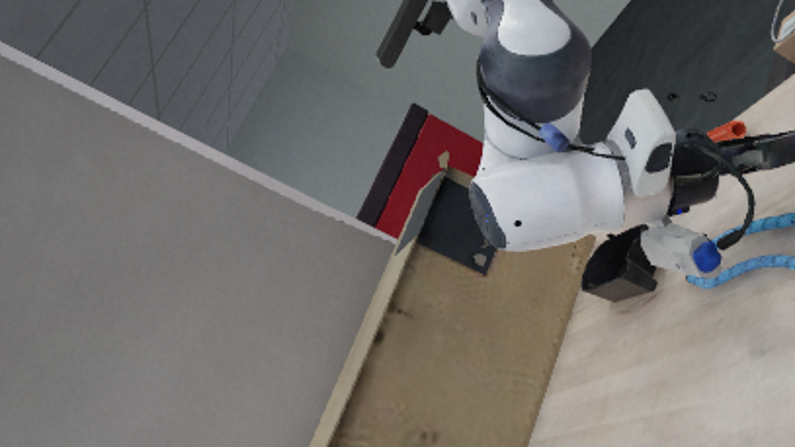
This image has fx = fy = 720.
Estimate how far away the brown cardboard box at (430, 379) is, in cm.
128.1
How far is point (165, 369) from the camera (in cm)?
164.2
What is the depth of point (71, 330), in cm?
159.3
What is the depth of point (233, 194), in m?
1.795
